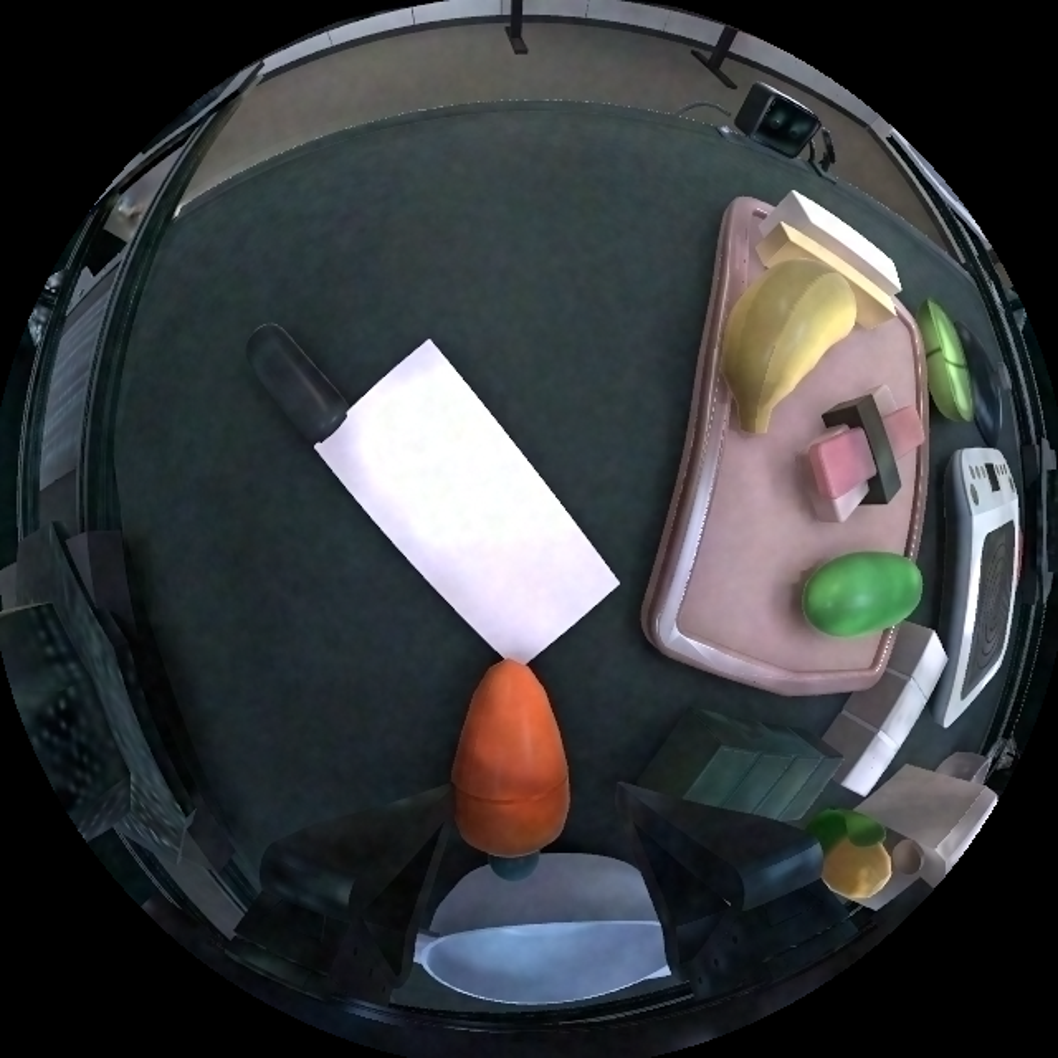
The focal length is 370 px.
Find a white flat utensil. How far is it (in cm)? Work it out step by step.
Position in the image: (410, 473)
Opposite edges: (368, 515), (490, 415)
Apparent span = √((490 - 368)² + (515 - 415)²) = 158 px
Actual span ≈ 5.1 cm
Distance = focal length · actual span / apparent span = 370 · 5.1 / 158 = 11.9 cm
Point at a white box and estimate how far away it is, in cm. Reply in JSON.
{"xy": [870, 726], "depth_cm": 11.0}
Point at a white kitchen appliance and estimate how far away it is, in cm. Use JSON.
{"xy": [951, 503], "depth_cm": 11.7}
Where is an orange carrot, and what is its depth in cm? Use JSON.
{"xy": [526, 777], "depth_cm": 9.5}
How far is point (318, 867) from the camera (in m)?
0.039
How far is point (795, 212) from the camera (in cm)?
8.7
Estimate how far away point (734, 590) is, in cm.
11.9
